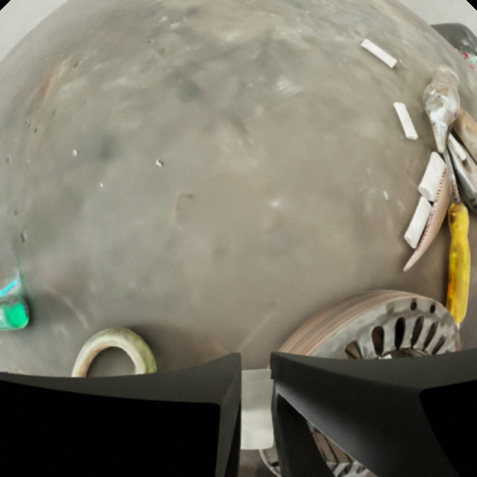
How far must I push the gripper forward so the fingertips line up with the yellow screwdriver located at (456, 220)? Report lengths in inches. 1.3 in.
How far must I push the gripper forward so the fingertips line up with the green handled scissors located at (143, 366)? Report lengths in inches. 1.3 in.
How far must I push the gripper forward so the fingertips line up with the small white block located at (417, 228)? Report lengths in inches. 1.7 in.
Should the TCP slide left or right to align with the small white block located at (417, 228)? Confirmed: right.
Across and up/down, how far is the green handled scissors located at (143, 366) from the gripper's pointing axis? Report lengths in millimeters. Shift 52 mm left and 21 mm down.
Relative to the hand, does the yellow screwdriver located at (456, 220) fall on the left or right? Right, I think.
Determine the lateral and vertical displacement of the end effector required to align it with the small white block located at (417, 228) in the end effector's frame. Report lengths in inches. Move the gripper 4.0 in right and 1.9 in up.
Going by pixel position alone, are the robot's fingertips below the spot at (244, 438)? No.
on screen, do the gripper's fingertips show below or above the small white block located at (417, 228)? In the picture, the gripper's fingertips are below the small white block located at (417, 228).
